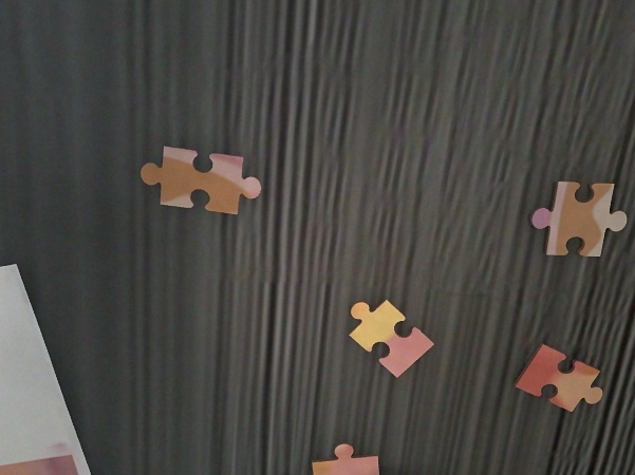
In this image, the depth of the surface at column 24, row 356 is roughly 0.163 meters.
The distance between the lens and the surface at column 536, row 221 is 0.156 meters.
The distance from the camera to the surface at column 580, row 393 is 0.170 meters.
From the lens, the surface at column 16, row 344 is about 0.162 meters away.
